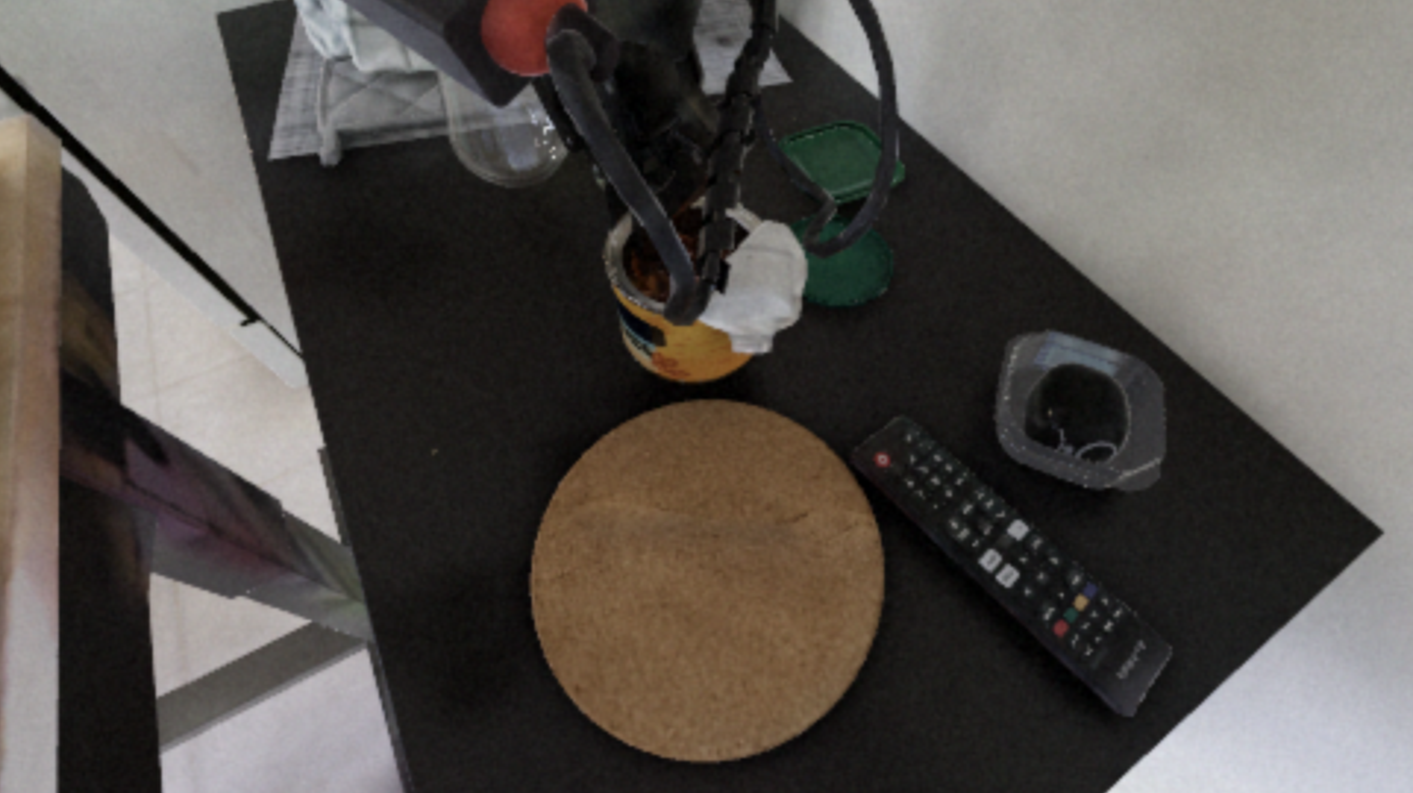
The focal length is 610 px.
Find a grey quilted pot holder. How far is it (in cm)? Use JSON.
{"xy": [415, 92], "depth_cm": 52.5}
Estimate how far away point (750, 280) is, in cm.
28.7
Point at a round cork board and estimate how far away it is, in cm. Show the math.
Location: (762, 627)
Endpoints: (707, 400), (707, 759)
Size in pixels = 759 - 400 = 359 px
Physical size ~ 18.1 cm
Distance = focal length * physical size / size in pixels = 610 * 18.1 / 359 = 30.8 cm
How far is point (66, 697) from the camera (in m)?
0.348
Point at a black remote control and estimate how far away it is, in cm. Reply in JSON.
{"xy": [1000, 538], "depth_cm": 31.6}
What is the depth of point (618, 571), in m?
0.312
